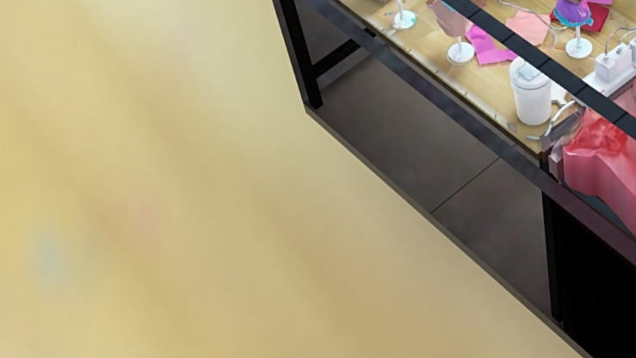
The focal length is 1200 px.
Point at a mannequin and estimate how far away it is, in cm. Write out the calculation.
Position in the image: (576, 47)
Edges: (556, 17), (589, 9)
Apparent size = sqrt((589 - 556)^2 + (17 - 9)^2) = 34 px
True size ≈ 7.8 cm
Depth = focal length * true size / apparent size = 1200 * 7.8 / 34 = 275.3 cm
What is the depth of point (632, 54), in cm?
275.0
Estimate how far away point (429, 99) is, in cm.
287.7
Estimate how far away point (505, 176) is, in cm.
354.2
